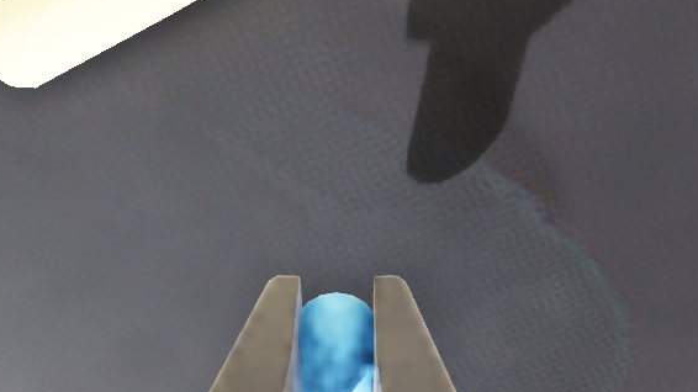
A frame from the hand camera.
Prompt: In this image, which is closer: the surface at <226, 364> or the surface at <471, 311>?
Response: The surface at <226, 364>

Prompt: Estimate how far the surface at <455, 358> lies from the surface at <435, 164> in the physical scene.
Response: About 33 millimetres

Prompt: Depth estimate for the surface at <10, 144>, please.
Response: About 133 millimetres

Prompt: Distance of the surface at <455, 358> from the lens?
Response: About 152 millimetres

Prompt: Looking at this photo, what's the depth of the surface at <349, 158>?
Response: About 134 millimetres

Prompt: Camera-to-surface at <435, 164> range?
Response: About 135 millimetres

